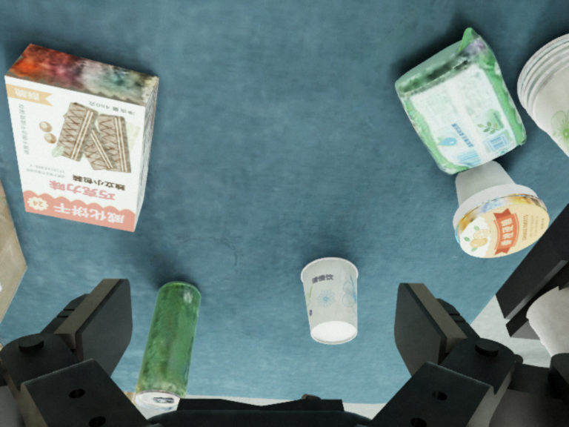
Of the green wet wipes pack @ (461, 104) and the point at (551, 323), the one sitting further away is the point at (551, 323).
The distance from the camera to the green drink can @ (166, 353) is 51.9 cm.
The depth of the point at (531, 114) is 37.3 cm.
Ranking the point at (507, 312) and the orange candy tub @ (501, 191) by depth, the farther comes out as the point at (507, 312).
